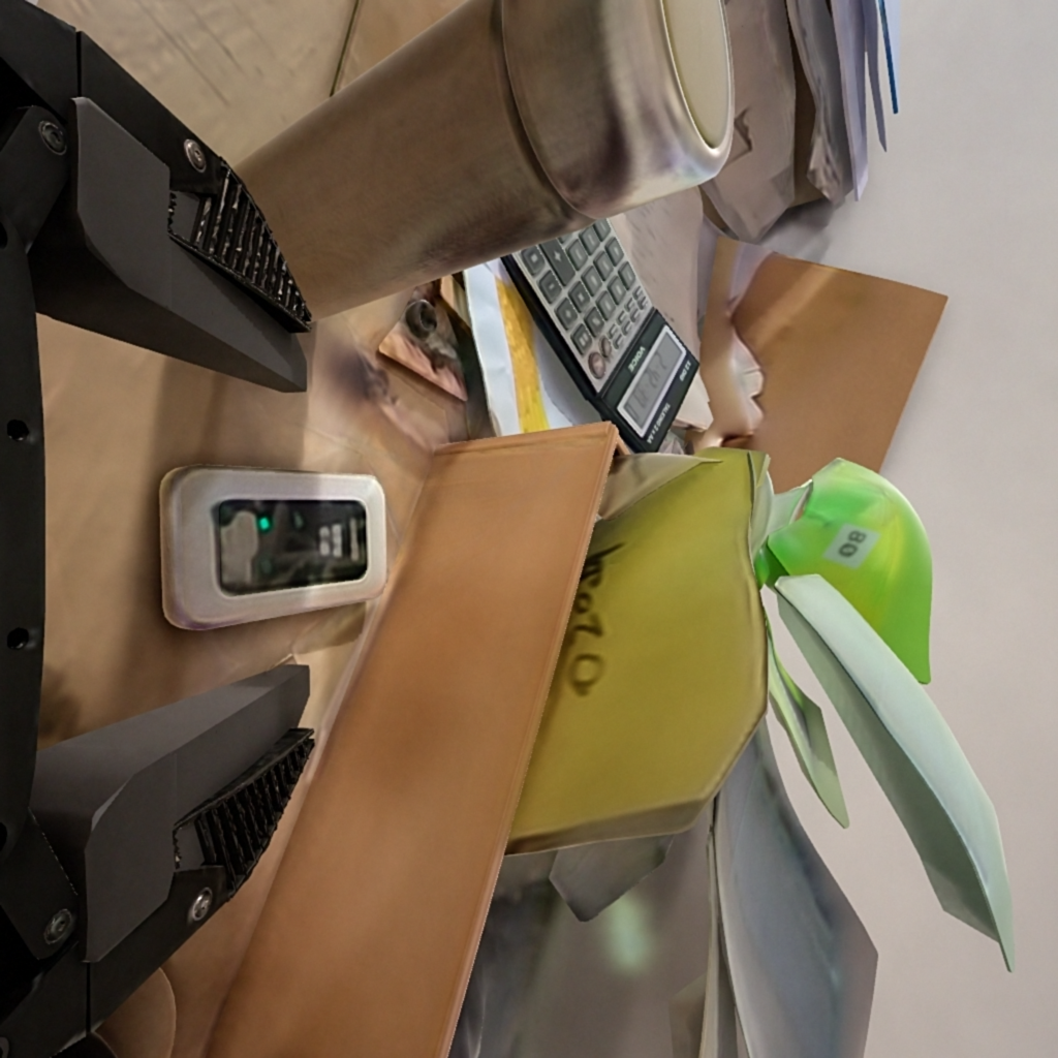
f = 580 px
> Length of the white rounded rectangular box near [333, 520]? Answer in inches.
3.8 inches
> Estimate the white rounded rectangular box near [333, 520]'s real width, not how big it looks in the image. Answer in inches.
2.4 inches
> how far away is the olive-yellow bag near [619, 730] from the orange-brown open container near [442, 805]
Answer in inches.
3.1 inches
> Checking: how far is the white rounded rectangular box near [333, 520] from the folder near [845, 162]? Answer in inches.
24.5 inches
